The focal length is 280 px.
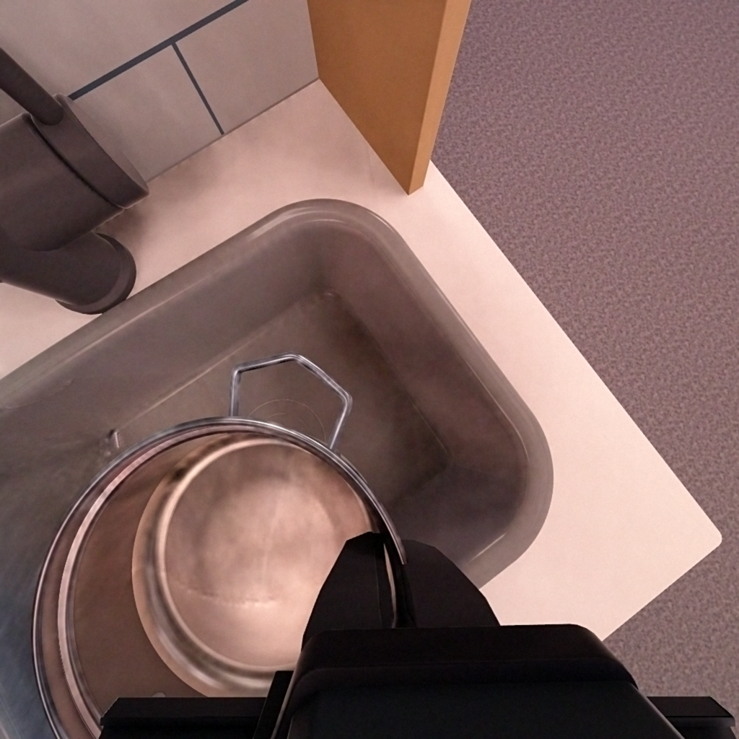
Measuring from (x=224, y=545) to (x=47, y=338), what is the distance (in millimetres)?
121

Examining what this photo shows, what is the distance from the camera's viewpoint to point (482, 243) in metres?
0.131

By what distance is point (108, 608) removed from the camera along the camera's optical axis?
8.8 centimetres

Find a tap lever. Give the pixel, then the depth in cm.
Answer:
[56, 124], 7.9 cm

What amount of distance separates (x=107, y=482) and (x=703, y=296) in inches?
49.71

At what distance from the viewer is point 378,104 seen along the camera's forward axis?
0.112 meters

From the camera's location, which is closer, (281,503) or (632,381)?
(281,503)

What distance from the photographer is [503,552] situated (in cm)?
11.1

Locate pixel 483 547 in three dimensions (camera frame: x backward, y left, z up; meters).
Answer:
(-0.113, -0.046, -0.071)

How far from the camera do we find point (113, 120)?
108 mm

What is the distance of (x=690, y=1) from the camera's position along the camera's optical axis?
0.893 m

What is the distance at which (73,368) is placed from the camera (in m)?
0.122

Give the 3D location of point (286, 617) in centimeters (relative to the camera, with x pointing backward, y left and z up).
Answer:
(-9.9, 2.9, -8.7)

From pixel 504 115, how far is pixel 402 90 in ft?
3.550

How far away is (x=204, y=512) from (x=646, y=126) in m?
1.401

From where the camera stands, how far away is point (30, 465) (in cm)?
14.7

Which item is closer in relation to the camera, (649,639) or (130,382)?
(130,382)

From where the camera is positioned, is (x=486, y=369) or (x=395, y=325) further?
(x=395, y=325)
